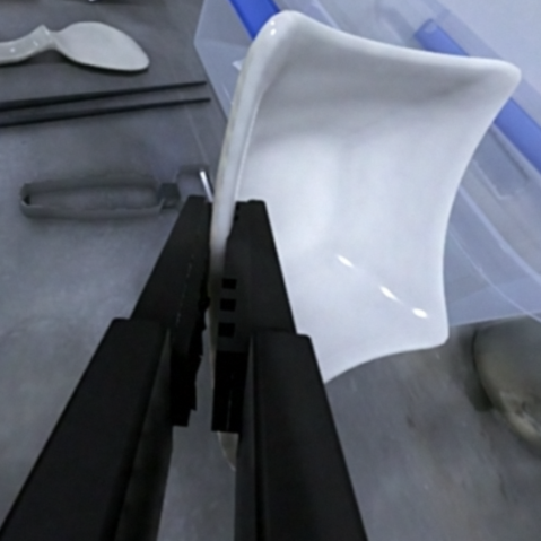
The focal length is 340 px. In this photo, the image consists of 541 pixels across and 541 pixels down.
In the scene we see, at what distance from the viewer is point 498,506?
0.291 meters

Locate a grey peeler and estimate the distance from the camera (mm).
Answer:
(173,197), 227 mm

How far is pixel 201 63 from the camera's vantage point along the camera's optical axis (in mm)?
327

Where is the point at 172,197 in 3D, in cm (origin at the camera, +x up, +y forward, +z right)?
(5.6, 22.6, -7.3)

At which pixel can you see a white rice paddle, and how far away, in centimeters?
(88, 43), 24.3 centimeters

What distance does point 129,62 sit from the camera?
0.260 metres

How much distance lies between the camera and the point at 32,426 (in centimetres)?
15.9

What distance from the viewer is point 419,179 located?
10.4 cm

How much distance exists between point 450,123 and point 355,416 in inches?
8.19

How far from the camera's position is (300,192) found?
10.3cm

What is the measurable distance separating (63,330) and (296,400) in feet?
0.611

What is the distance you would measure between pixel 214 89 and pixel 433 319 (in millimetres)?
310

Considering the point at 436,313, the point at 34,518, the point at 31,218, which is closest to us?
the point at 34,518

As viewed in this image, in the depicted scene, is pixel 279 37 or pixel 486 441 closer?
pixel 279 37

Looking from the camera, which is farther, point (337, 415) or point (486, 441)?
point (486, 441)

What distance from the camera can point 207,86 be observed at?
12.44 inches

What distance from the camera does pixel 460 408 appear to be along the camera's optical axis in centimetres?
31.1

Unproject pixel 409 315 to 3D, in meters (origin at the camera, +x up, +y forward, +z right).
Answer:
(-0.010, 0.118, 0.041)

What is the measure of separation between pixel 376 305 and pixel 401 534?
0.610 ft
